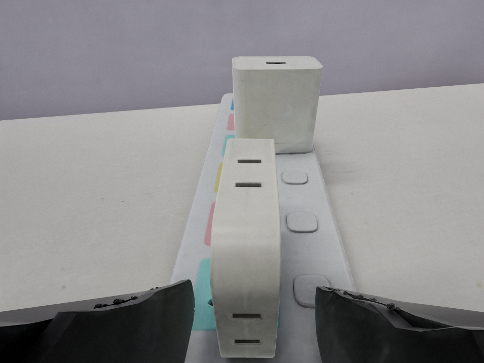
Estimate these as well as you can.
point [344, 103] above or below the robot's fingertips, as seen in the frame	above
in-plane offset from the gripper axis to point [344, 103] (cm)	10.7 to the right; 2.0 down
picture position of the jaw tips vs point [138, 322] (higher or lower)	higher
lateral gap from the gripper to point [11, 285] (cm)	12.9 to the left
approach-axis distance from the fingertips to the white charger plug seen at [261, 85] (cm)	12.7
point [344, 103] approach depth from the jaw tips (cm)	32.1
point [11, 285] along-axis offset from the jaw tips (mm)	51
